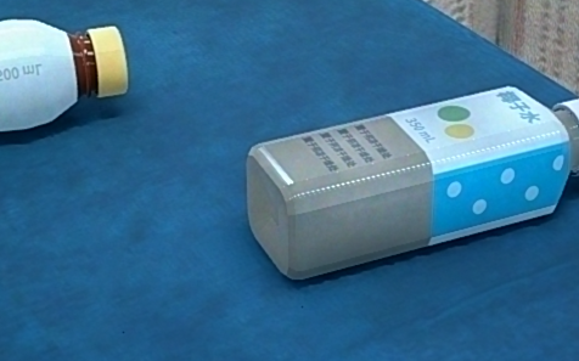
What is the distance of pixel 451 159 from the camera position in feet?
2.548

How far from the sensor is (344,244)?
771 millimetres

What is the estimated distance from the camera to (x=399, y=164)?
76.9cm

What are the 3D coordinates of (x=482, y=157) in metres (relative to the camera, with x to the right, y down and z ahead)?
(0.098, -0.012, 0.783)

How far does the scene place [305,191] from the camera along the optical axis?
75.1 cm

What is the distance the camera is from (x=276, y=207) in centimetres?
77.7

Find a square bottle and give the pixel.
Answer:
[344,196]

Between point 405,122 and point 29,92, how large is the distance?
218mm

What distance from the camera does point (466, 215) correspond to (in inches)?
31.31

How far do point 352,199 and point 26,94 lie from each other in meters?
0.219

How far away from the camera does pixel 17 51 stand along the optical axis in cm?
87.2

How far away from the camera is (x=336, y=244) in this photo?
0.769m

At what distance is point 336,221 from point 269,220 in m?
0.044

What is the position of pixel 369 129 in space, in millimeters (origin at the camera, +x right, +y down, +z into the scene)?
(41, -26, 796)
